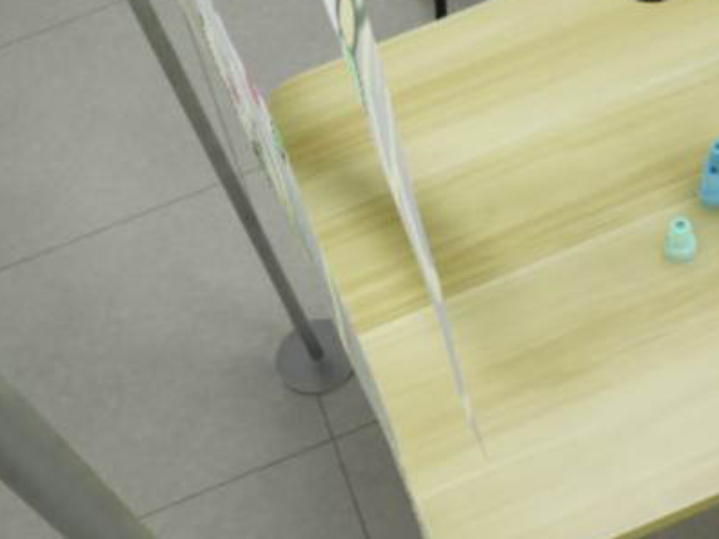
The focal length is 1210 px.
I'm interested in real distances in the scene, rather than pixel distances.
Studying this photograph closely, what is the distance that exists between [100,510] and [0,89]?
90.12 inches

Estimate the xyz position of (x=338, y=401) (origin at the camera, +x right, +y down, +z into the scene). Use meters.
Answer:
(-0.033, 0.211, 1.926)

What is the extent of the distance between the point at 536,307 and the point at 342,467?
33.96 inches

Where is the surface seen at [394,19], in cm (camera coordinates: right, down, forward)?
(7.1, -49.2, 241.0)

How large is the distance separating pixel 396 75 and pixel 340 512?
0.79 m

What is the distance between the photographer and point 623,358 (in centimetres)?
100.7

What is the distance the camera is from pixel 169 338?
207.9 centimetres

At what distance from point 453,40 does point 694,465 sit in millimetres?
543

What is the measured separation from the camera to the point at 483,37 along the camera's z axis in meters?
1.27

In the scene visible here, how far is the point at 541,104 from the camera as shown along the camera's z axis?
3.916 ft

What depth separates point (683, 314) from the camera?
101.8cm

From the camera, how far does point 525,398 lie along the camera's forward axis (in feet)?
3.31

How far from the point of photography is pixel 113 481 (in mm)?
1939

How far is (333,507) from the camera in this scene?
1.82 metres

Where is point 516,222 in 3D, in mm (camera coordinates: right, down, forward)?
(145, -44, 1117)

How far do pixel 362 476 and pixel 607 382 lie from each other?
89.3cm

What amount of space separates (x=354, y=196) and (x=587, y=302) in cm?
26.1

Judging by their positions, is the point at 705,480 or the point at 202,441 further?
the point at 202,441

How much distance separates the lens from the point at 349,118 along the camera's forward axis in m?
1.24
